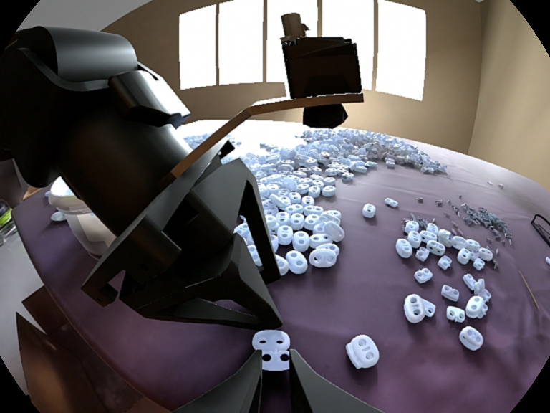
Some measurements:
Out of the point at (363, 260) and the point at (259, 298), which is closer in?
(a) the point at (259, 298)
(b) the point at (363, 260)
(a)
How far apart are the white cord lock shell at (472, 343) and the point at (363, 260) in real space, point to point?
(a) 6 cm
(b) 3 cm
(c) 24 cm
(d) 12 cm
(d)
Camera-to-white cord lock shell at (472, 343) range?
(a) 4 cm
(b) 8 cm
(b)
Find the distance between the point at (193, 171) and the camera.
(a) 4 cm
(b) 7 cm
(b)
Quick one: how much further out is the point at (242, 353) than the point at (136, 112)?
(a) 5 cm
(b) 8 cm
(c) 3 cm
(a)
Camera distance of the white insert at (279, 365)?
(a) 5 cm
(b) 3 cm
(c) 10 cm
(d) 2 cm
(c)
